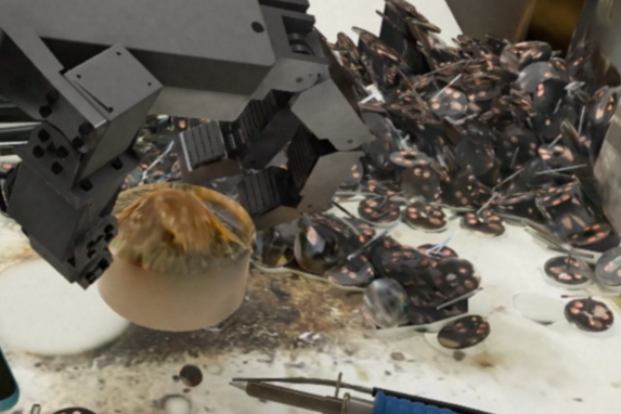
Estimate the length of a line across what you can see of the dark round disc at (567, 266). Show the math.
True size: about 2.5 cm
Edge pixels: (545, 262), (590, 271)
Size in the image = sqrt((590 - 545)^2 + (271 - 262)^2) = 46 px
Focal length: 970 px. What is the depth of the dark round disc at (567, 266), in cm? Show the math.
Distance from the camera = focal length * true size / size in the image = 970 * 2.5 / 46 = 52.7 cm
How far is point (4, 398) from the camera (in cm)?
40.7
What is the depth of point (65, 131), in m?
0.29
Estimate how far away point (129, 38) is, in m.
0.32
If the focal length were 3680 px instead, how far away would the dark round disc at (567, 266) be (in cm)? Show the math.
Distance from the camera = focal length * true size / size in the image = 3680 * 2.5 / 46 = 200.0 cm
